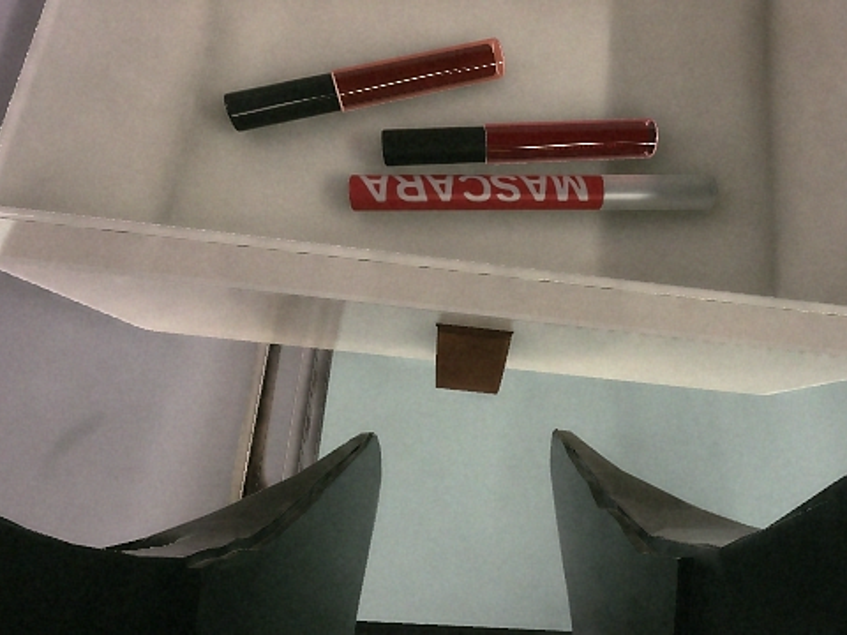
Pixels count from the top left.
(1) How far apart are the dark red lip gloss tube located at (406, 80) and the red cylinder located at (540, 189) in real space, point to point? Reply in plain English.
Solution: That's roughly 6.6 cm.
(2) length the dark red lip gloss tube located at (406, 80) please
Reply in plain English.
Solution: It's 6.5 cm long.
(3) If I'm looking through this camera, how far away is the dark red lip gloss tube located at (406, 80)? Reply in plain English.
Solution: 20.8 cm.
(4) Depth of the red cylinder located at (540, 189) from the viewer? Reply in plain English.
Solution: 20.2 cm from the camera.
